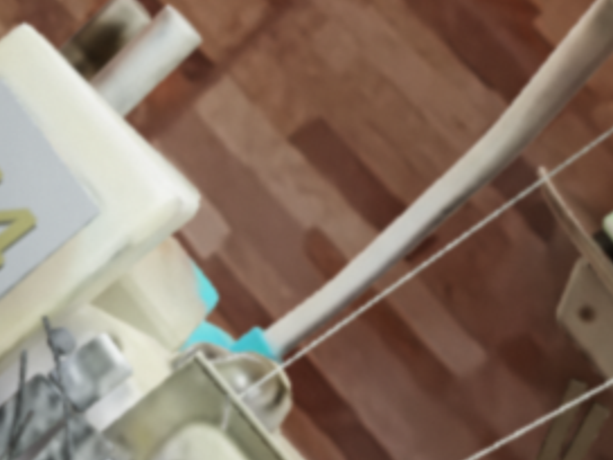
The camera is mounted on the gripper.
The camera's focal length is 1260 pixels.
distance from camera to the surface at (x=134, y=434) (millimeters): 243
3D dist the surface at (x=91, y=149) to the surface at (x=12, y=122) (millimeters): 15
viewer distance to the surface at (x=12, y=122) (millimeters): 221
